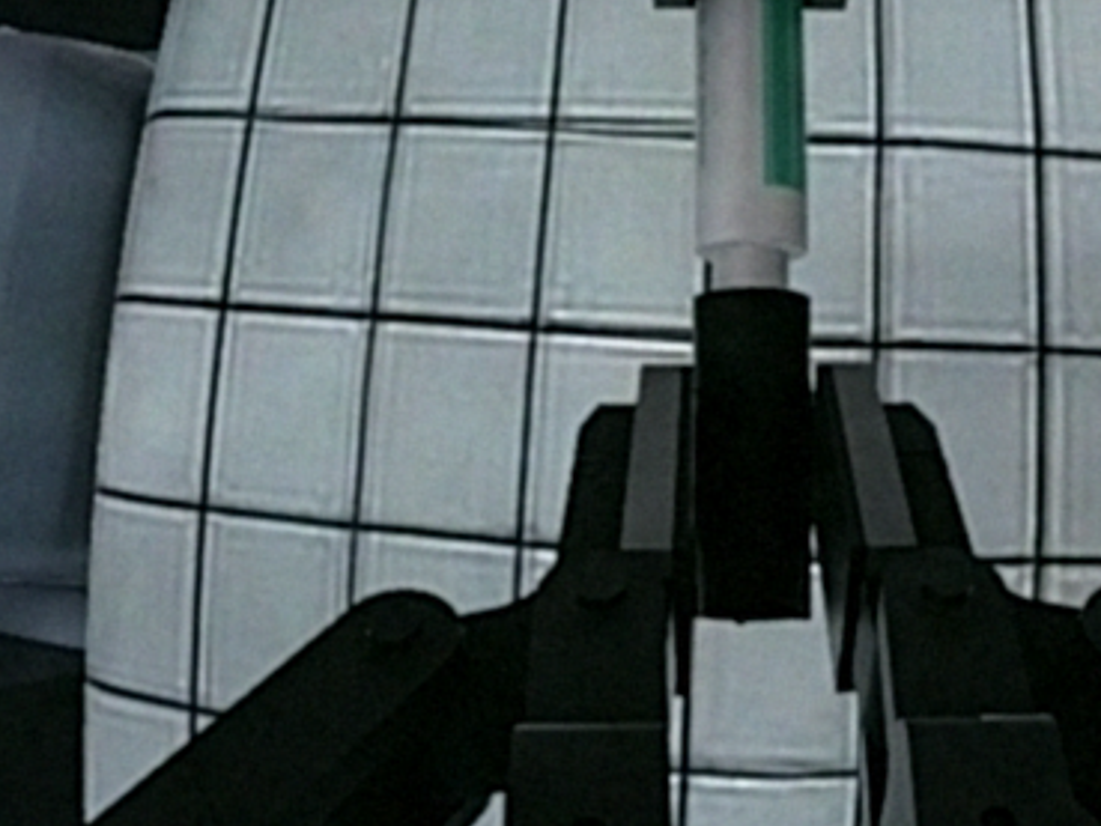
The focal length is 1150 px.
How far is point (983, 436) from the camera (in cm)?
24.3
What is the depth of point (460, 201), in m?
0.256
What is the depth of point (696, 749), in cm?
22.8
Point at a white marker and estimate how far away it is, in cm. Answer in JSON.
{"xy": [765, 99], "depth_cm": 15.0}
